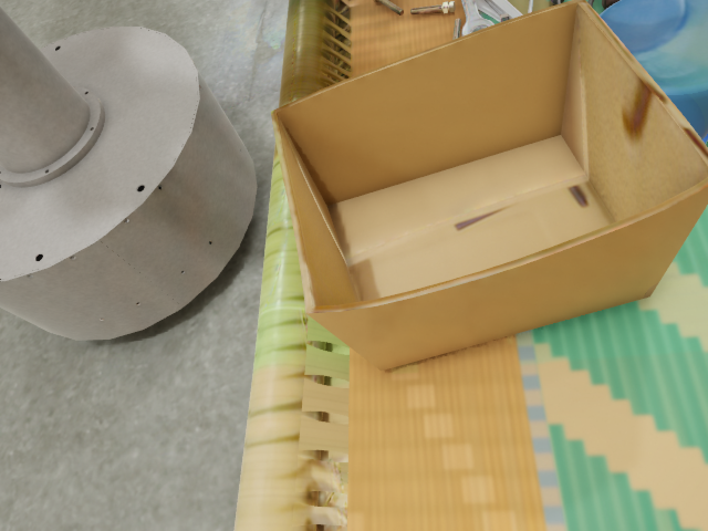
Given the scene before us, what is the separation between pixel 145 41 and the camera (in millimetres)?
890

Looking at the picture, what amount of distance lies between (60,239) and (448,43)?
0.61 metres

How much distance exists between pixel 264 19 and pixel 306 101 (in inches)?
44.64

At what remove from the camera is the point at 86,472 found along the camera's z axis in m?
0.84

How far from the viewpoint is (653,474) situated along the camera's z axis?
0.913 feet

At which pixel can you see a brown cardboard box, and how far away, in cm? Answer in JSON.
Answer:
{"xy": [551, 137], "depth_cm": 36.9}

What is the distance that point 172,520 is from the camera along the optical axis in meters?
0.77

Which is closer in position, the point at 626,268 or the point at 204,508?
the point at 626,268

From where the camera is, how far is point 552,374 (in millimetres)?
314

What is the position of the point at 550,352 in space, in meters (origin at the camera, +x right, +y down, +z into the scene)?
(0.119, 0.053, 0.321)

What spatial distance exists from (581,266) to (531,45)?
146 millimetres

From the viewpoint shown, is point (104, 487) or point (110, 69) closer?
point (104, 487)

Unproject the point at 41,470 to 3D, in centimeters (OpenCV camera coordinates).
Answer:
(-50.9, 33.4, 85.9)

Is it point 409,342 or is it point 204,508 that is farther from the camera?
point 204,508

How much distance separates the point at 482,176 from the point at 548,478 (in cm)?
19.5

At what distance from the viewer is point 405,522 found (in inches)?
11.61

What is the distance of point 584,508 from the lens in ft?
0.91

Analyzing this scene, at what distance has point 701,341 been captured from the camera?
11.95 inches
